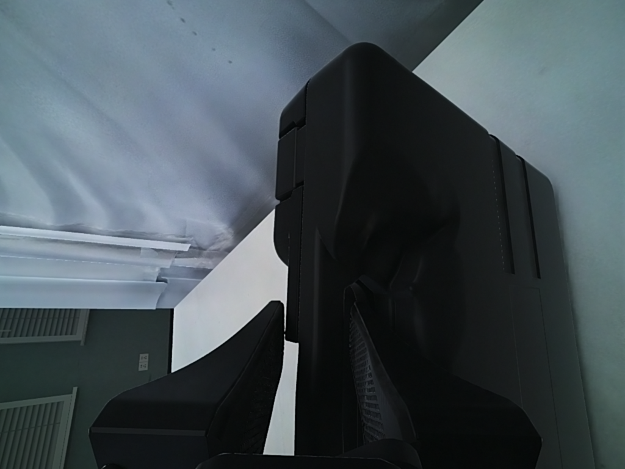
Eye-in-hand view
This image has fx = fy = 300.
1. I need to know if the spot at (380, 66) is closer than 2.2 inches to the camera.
No.
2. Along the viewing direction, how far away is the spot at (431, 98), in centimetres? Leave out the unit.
12.9
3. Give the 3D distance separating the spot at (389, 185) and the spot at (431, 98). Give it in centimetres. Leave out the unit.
5.1
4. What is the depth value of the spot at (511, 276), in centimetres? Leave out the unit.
15.2
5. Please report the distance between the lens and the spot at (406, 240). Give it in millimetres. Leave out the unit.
124
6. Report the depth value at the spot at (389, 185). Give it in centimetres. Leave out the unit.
10.8
